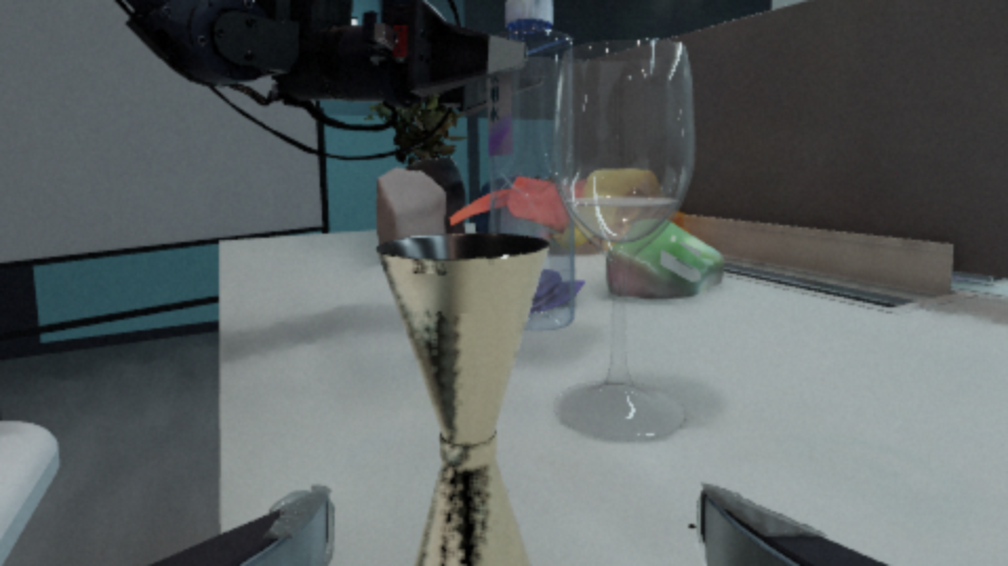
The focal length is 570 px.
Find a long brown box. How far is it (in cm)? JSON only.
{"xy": [781, 251], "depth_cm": 74.4}
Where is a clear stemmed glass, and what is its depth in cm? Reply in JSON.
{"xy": [611, 89], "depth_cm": 27.2}
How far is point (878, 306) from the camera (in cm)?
53.6
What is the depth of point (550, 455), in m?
0.278
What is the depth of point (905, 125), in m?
0.630
